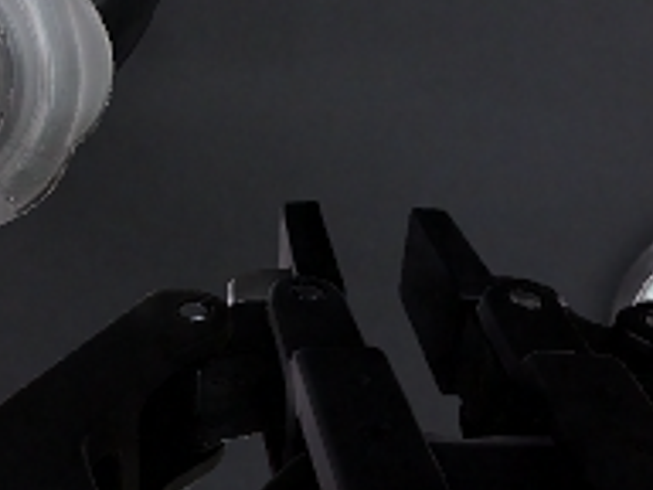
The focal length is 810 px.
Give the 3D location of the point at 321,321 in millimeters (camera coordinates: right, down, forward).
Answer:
(-2, 11, 118)

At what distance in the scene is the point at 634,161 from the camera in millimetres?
462

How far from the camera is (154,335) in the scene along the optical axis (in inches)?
4.35

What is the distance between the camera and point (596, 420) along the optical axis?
97 mm

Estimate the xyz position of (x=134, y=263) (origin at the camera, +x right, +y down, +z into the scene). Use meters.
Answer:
(-0.112, 0.010, 0.448)

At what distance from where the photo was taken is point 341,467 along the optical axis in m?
0.084

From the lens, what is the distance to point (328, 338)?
114mm

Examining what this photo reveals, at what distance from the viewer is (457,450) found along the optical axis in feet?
0.324

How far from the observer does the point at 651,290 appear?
475 mm

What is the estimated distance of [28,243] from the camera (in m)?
0.434

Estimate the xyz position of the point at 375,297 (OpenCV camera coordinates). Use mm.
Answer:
(24, 30, 478)

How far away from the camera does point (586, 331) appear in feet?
0.442
